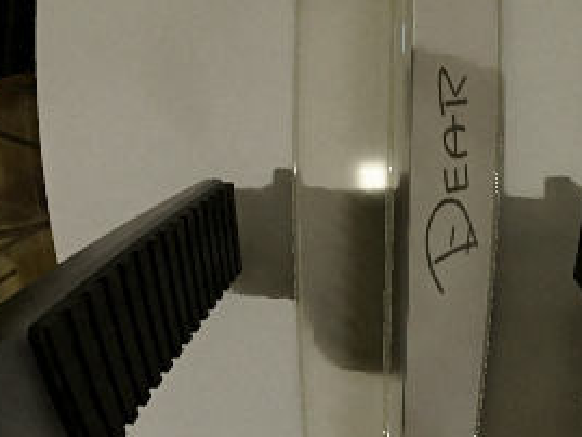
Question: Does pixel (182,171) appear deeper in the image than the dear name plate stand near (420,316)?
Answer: Yes.

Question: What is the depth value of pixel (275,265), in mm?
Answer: 156 mm.

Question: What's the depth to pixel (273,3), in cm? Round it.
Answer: 15 cm.

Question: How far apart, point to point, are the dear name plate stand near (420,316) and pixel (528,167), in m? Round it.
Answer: 0.06 m.

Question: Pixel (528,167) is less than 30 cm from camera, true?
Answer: Yes.

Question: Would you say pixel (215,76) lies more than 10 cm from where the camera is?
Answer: Yes.

